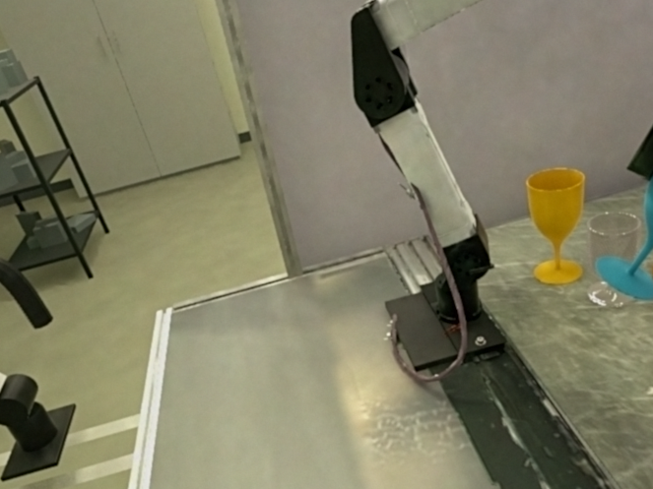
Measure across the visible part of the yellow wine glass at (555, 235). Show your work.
Real size ≈ 18.4 cm
Endpoints: (555, 168), (555, 284)
Apparent size = 284 - 168 = 116 px
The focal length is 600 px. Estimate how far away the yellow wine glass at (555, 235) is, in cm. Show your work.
Depth = focal length · real size / apparent size = 600 · 18.4 / 116 = 95.2 cm
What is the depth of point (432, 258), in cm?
111.6
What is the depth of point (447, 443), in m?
0.727
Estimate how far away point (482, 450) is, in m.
0.706
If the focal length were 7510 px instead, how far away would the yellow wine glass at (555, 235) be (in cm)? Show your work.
Depth = focal length · real size / apparent size = 7510 · 18.4 / 116 = 1191.2 cm
